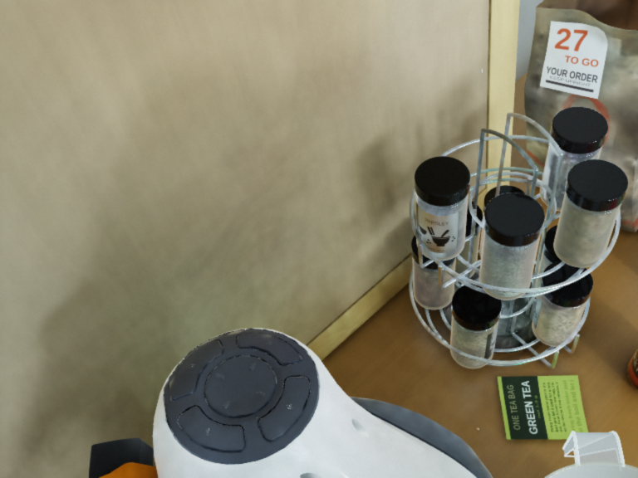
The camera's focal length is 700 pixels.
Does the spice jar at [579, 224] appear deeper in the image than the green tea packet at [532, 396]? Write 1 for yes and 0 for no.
0
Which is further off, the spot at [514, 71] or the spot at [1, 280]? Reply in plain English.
The spot at [514, 71] is further.
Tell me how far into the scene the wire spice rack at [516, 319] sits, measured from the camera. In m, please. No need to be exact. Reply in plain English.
The wire spice rack at [516, 319] sits about 0.73m away.
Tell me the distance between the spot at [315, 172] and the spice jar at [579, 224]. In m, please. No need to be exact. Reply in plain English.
Around 0.22m.
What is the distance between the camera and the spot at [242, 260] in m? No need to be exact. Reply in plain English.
Looks like 0.57m.
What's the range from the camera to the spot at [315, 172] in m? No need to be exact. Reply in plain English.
Estimated at 0.57m.
